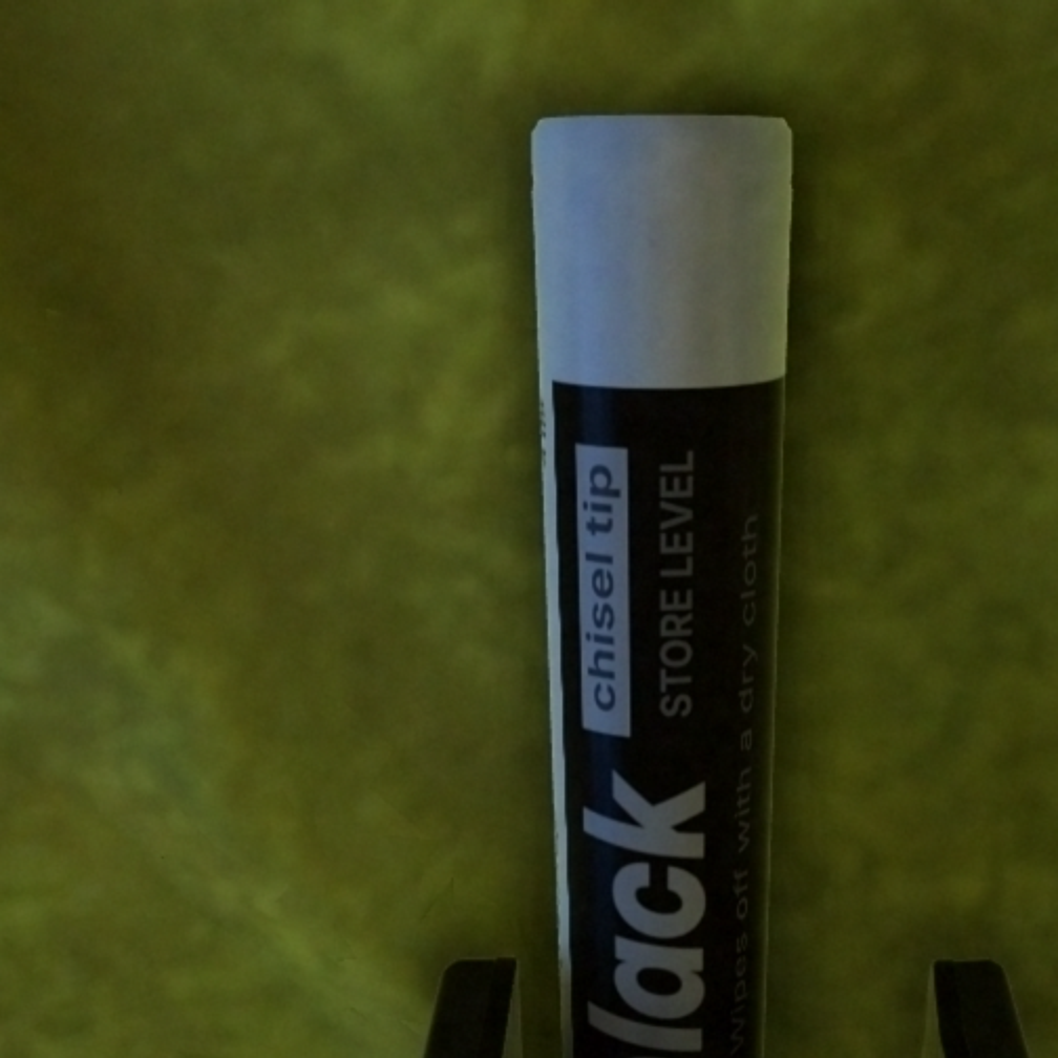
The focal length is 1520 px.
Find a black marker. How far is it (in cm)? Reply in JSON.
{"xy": [666, 412], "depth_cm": 10.4}
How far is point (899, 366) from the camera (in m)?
0.125
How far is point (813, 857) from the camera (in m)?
0.138
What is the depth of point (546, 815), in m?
0.136
